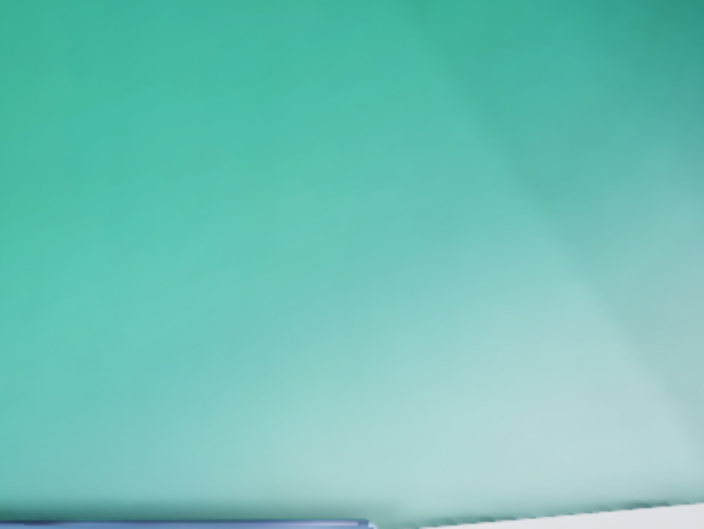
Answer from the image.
Input: From the camera, how far is pixel (616,115)?
Output: 15.3 cm.
Input: What's the distance to pixel (391,171) from the camera position?
Output: 15.1 cm.
Input: Check: pixel (520,251) nearer than 7.1 cm to camera? (Y/N)
Output: N.
Input: how far away is pixel (598,308) from pixel (623,227)
Output: 1.0 cm.
